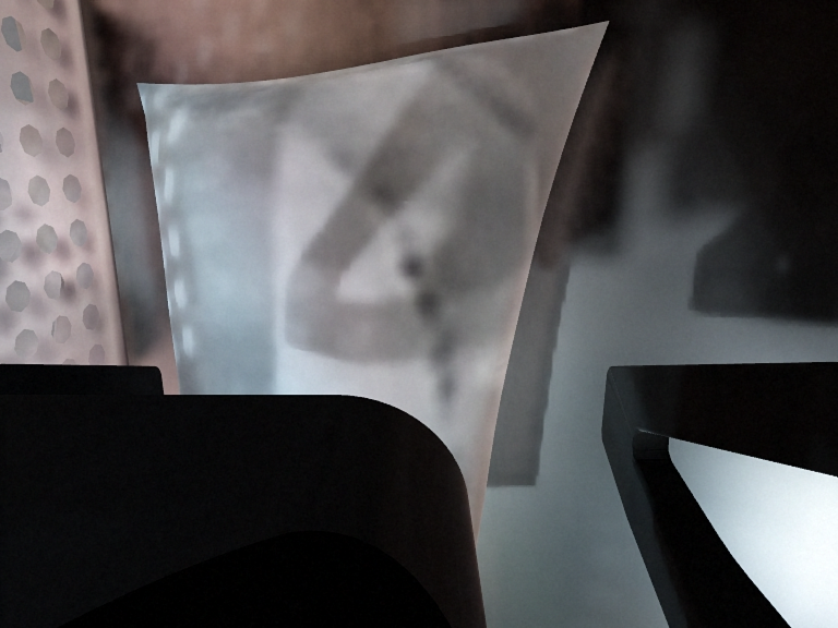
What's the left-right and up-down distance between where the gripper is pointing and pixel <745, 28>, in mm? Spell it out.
right: seventy-two millimetres and up: sixty-eight millimetres

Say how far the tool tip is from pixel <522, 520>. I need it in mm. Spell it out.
seventy-five millimetres

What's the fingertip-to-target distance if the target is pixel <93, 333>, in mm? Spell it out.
one hundred five millimetres

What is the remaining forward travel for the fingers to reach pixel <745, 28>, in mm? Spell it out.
thirty millimetres

